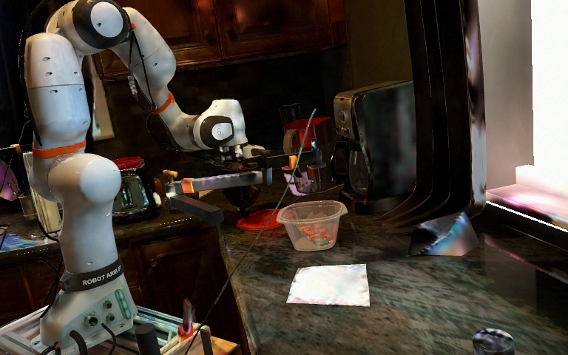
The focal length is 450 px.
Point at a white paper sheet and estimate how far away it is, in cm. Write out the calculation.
Location: (330, 290)
Endpoints: (291, 285), (368, 285)
Apparent size = 368 − 291 = 77 px
Real size ≈ 15.6 cm
Distance = focal length × real size / apparent size = 450 × 15.6 / 77 = 91.2 cm
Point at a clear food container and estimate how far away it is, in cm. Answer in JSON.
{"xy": [305, 233], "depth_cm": 106.5}
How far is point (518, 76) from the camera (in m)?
1.088
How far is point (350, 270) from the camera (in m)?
0.952
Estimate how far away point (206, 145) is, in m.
1.187
